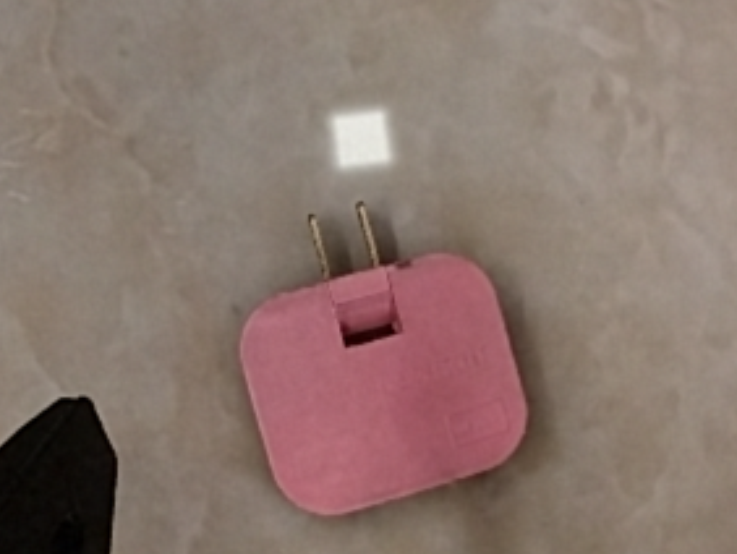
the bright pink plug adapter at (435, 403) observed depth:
20.7 cm
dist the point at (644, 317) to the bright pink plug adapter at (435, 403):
6.9 cm
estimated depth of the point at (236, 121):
22.0 cm
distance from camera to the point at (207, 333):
21.8 cm
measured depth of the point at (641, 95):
23.4 cm
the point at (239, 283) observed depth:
21.9 cm
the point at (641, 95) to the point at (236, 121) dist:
11.6 cm
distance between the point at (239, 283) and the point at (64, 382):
5.4 cm
